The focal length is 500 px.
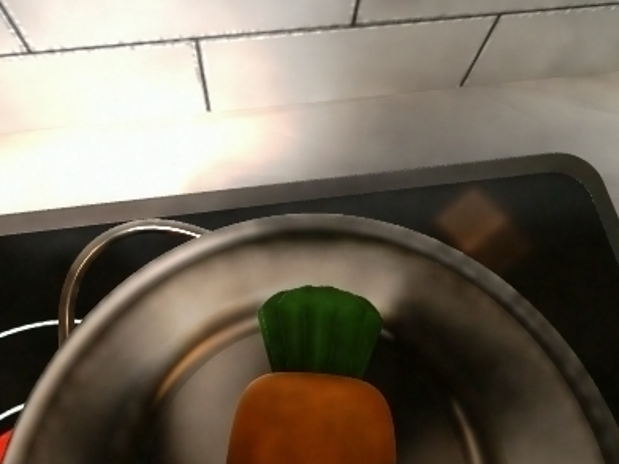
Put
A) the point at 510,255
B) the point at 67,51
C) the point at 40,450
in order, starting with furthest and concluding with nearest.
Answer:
the point at 510,255
the point at 67,51
the point at 40,450

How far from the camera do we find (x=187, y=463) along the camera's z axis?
0.455 feet

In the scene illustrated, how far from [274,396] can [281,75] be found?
117 mm

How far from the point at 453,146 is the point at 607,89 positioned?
0.233 ft

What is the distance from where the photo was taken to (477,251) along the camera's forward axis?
171 millimetres

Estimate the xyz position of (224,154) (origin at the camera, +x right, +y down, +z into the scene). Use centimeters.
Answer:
(-3.2, -2.8, 18.3)

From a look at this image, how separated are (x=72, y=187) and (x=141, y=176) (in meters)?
0.024

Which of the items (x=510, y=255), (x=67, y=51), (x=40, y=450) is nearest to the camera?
(x=40, y=450)

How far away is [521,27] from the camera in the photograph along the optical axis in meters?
0.175

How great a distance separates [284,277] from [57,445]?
0.222ft

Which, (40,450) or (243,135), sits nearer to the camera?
(40,450)

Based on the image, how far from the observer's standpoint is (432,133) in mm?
192

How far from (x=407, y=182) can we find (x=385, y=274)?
59mm

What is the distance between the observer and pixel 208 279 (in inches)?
4.79

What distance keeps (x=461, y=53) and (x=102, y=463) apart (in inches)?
6.86

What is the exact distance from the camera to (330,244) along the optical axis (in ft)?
0.388

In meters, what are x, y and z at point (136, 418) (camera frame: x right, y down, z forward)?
(-0.050, 0.054, 0.140)

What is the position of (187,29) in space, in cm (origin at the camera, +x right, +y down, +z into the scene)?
(-3.7, -6.1, 15.0)

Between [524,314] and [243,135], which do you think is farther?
[243,135]

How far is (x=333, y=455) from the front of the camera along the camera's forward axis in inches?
3.66

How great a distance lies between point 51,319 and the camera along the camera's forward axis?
0.500 feet

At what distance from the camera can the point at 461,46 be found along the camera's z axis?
0.179 metres

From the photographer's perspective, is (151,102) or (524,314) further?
(151,102)
